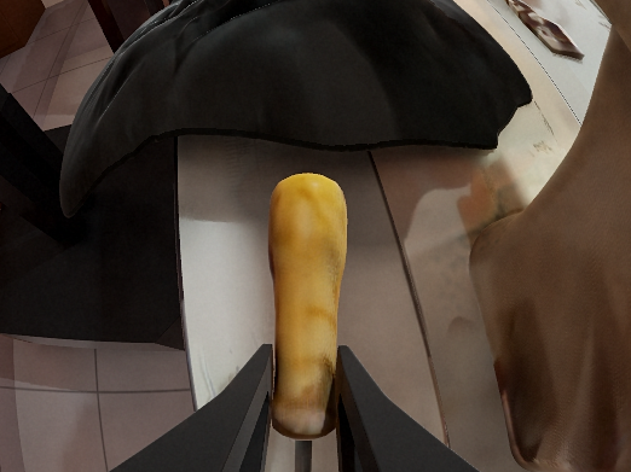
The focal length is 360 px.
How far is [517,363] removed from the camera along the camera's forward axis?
0.456ft

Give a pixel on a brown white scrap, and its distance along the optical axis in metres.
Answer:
(565, 44), 0.249 metres

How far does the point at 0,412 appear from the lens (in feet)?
2.412

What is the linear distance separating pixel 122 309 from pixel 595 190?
2.498 feet

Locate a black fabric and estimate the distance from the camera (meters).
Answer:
[312, 83], 0.156 meters

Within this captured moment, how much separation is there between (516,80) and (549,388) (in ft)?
0.715

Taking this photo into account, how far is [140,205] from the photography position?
745mm

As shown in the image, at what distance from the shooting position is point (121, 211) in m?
0.738

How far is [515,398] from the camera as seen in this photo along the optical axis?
0.460 ft

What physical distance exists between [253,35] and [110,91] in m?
0.102

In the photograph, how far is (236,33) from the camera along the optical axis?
0.491 feet

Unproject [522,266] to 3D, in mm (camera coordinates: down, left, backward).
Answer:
(13, -86, -132)

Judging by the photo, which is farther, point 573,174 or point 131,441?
point 131,441

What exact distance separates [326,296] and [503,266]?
0.093 meters

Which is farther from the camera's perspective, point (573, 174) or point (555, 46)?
point (555, 46)

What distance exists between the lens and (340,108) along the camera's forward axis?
162mm

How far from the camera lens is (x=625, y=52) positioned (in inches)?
2.68

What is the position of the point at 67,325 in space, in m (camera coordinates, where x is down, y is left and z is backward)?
(0.198, 0.534, -0.635)

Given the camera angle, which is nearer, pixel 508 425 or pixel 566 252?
pixel 566 252
